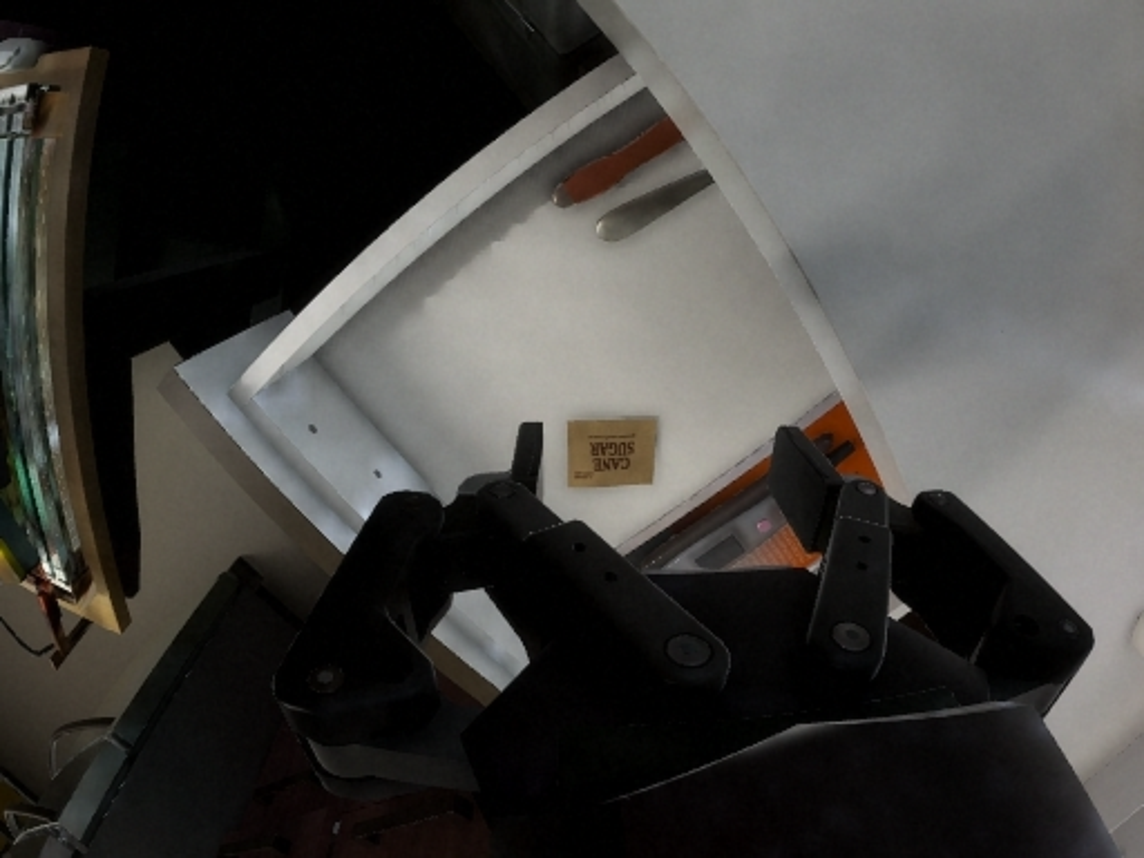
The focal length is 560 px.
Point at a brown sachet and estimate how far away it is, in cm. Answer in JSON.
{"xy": [608, 465], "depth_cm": 38.2}
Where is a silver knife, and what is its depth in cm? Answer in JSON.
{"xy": [606, 226], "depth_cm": 32.2}
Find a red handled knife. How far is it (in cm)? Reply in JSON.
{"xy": [588, 179], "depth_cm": 30.4}
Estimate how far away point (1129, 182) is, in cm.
16.5
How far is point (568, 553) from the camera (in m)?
0.090
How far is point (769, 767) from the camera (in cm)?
3.7
